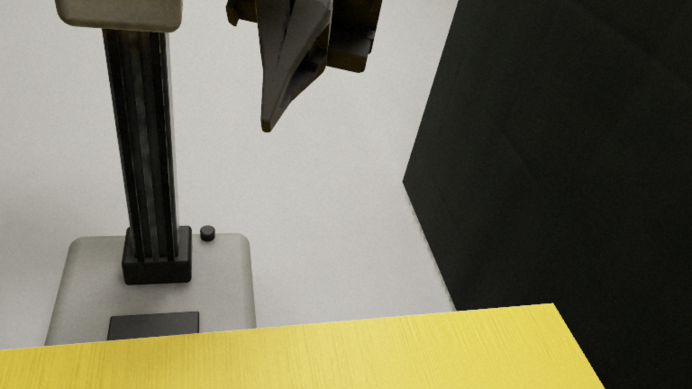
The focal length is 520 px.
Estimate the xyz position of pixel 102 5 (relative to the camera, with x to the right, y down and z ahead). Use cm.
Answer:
(-34.1, -26.4, 73.4)

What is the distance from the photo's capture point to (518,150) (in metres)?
1.293

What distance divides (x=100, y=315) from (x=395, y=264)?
35.99 inches

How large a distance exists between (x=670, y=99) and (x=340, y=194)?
1259 mm

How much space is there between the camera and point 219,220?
1777mm

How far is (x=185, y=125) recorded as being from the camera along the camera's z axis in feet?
7.034

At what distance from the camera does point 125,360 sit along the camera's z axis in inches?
22.11

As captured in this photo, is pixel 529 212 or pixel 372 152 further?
pixel 372 152

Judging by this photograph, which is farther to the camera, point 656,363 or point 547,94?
point 547,94

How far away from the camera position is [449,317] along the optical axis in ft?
2.226

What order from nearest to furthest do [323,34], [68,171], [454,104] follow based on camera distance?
[323,34] < [454,104] < [68,171]

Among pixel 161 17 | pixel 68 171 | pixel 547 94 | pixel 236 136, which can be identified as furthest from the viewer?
pixel 236 136

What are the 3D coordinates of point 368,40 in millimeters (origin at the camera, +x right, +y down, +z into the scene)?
(15, -103, 352)

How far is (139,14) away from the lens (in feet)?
2.467

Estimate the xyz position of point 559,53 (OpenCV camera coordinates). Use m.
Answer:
(0.465, -0.307, 1.139)

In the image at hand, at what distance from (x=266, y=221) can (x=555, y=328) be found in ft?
4.099

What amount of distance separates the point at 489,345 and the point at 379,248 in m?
1.151

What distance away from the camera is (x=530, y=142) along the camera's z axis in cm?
124.6

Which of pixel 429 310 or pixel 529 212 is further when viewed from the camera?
pixel 429 310

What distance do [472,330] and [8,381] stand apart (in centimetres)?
52.1

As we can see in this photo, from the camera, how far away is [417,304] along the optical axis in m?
1.646

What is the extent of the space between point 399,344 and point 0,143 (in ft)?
6.037

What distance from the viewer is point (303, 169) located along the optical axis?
205.7 cm
